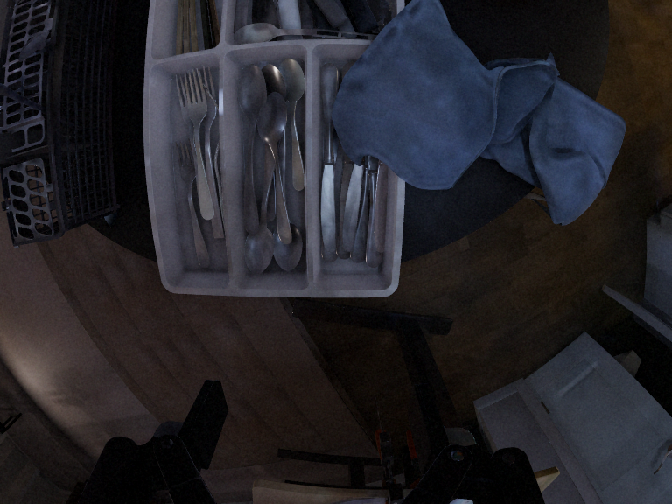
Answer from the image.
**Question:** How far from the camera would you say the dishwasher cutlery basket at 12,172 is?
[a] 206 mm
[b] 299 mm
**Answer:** [a]

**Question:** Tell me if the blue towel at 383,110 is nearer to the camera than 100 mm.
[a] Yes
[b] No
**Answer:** [b]

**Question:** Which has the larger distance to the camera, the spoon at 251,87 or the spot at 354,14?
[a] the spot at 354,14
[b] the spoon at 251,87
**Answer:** [b]

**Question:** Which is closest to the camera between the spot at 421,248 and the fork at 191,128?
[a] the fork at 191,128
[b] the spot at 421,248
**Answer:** [a]

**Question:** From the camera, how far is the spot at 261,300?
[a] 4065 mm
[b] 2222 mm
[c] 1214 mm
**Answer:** [c]

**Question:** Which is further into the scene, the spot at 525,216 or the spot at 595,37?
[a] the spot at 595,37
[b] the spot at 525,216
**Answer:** [b]

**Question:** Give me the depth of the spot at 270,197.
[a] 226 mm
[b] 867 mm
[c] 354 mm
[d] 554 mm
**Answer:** [c]

